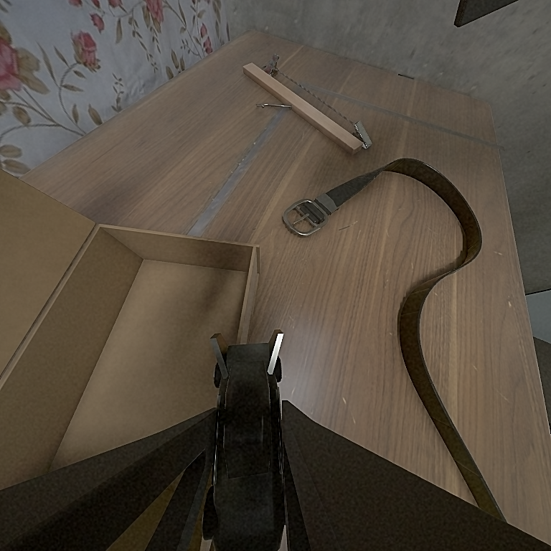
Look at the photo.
How big is the sideways gap from the hand to the belt @ (422, 389), and which way? I need it in m.
right: 0.161 m
what's the forward distance to the belt @ (422, 389) from the fingertips along the gripper's pointing direction
I need it in m.
roughly 0.104 m
